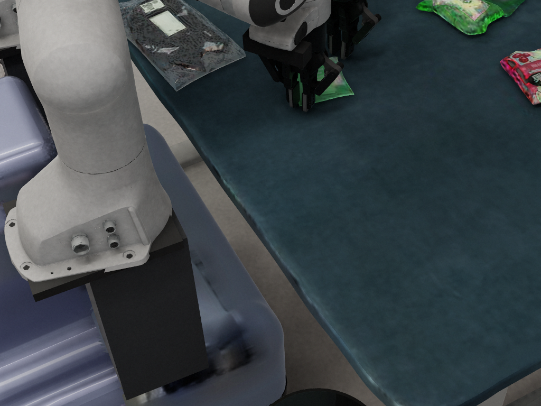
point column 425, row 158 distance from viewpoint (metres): 1.31
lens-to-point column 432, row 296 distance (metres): 1.15
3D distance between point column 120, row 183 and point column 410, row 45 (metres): 0.58
